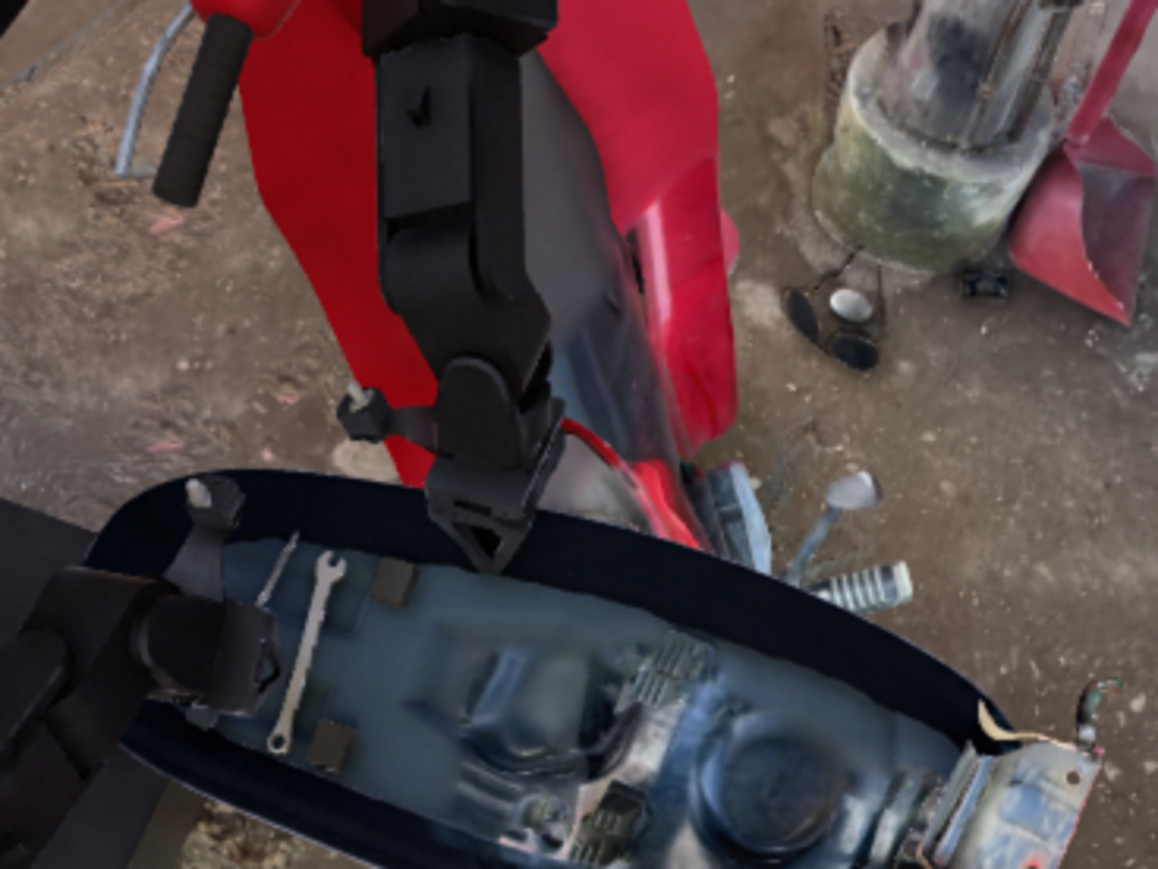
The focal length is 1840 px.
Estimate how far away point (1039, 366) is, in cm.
226.1
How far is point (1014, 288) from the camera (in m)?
2.316
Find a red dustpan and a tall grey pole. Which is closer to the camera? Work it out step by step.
Red dustpan: at (1106, 171), depth ~ 242.3 cm
Tall grey pole: at (933, 102), depth ~ 213.8 cm
Compare the depths: 213.8 < 242.3
Closer to the camera: tall grey pole
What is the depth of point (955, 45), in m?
2.064
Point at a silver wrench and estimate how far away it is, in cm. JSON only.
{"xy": [322, 593], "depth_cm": 127.1}
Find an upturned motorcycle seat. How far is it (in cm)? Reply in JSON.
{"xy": [819, 741], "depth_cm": 116.3}
